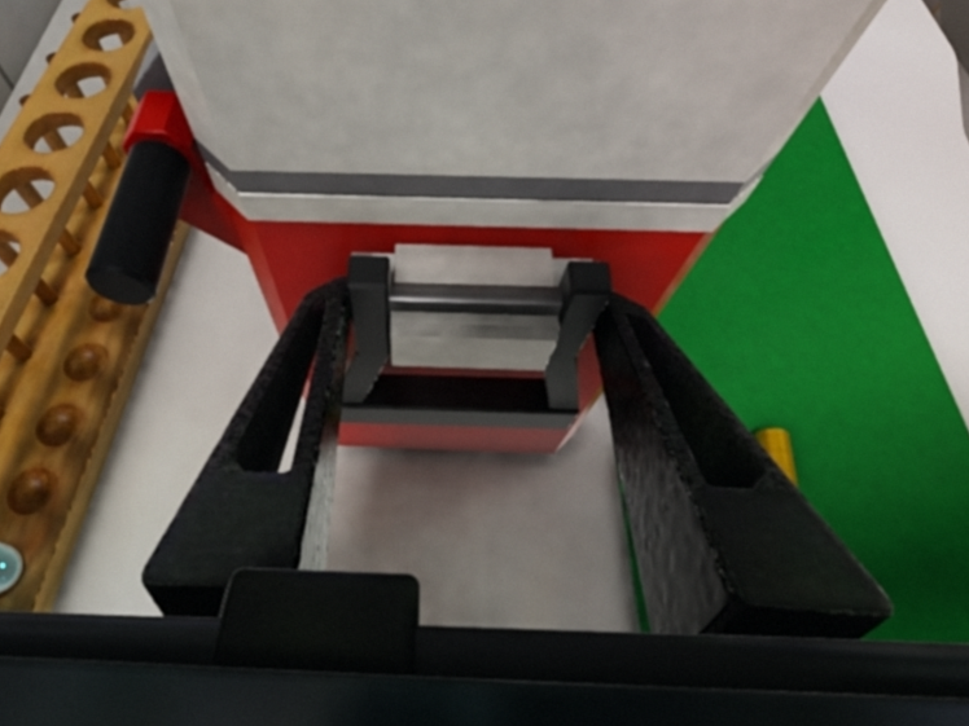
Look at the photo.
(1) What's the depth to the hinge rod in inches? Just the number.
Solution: 4.2
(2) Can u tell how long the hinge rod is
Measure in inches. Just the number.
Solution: 1.3
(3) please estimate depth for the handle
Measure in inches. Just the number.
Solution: 4.5
